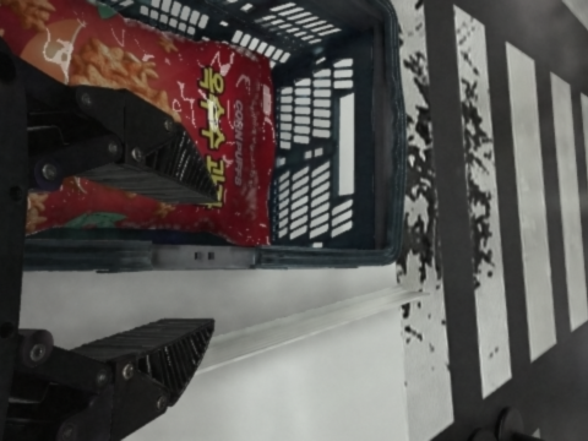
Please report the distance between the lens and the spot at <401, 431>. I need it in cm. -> 53.1 cm.
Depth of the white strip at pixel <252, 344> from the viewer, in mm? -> 363 mm.
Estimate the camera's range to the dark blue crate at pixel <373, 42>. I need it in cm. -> 31.8 cm.
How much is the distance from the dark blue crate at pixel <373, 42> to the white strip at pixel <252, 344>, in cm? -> 27.5 cm.
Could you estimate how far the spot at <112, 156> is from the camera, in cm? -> 12.5 cm.
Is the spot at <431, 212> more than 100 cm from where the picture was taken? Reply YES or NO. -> YES.
